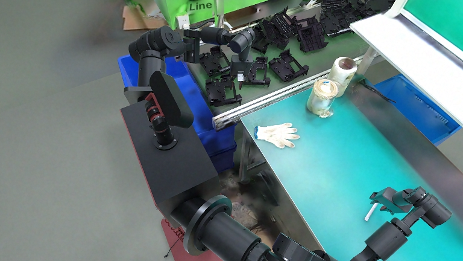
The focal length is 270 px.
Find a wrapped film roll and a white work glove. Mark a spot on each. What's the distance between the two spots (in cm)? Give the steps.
Wrapped film roll: pixel (320, 104), depth ≈ 137.8 cm
White work glove: pixel (278, 133), depth ≈ 137.9 cm
Gap in the image plane ≈ 25.9 cm
Depth gap = 137.9 − 137.8 = 0.1 cm
Distance = √(gap in the image plane² + depth gap²) = √(25.9² + 0.1²) = 25.9 cm
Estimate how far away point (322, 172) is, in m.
1.281
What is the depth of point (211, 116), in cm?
198.0
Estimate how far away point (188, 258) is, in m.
1.780
